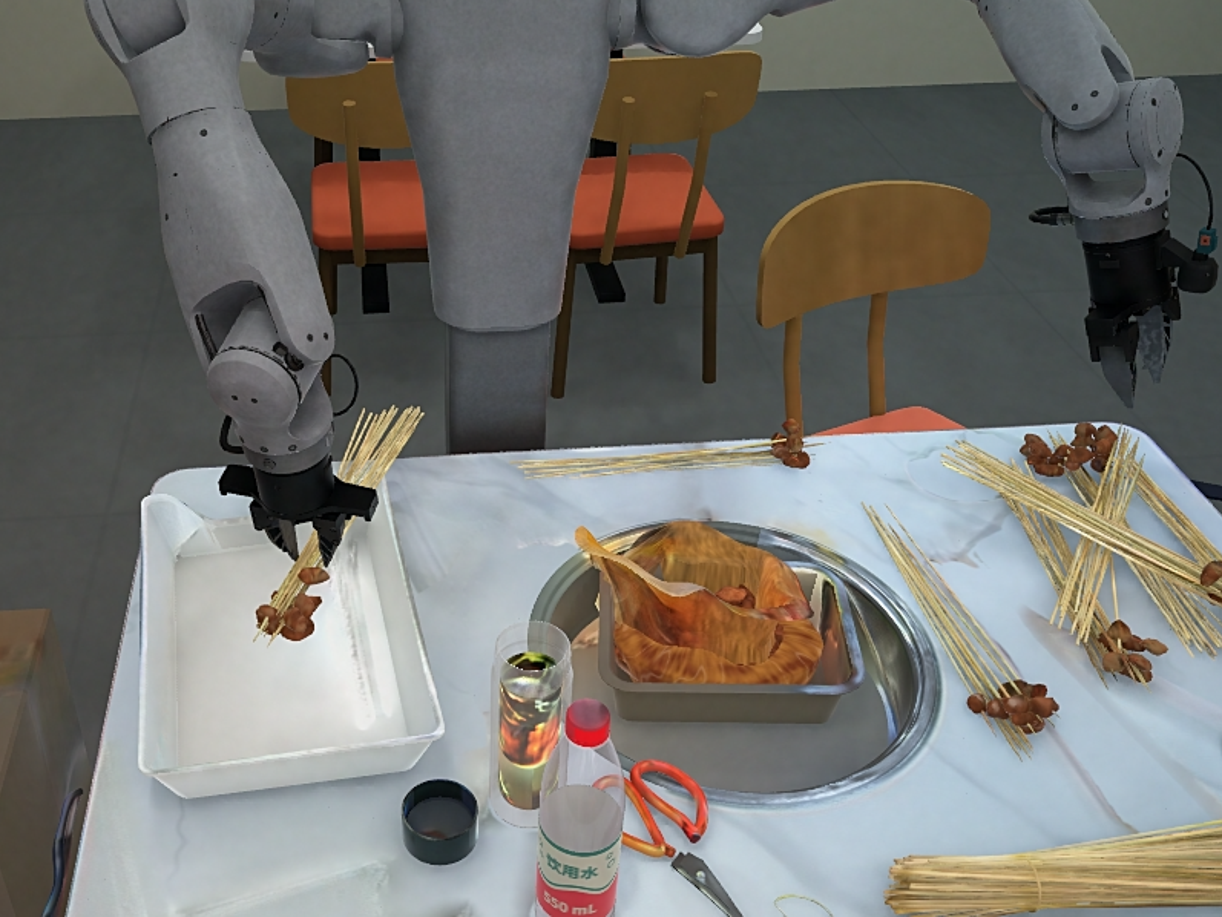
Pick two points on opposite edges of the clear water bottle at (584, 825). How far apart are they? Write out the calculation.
Real size ≈ 6.1 cm
Endpoints: (538, 823), (622, 828)
Size in pixels = √((622 − 538)² + (828 − 823)²) = 84 px
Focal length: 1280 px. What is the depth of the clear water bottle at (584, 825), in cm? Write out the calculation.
Distance from the camera = focal length × real size ÷ size in pixels = 1280 × 6.1 ÷ 84 = 93.0 cm
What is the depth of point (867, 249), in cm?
202.2
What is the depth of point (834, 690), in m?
1.218
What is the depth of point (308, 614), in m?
1.126
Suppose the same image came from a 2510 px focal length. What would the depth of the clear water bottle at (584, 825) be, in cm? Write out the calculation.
Distance from the camera = focal length × real size ÷ size in pixels = 2510 × 6.1 ÷ 84 = 182.3 cm
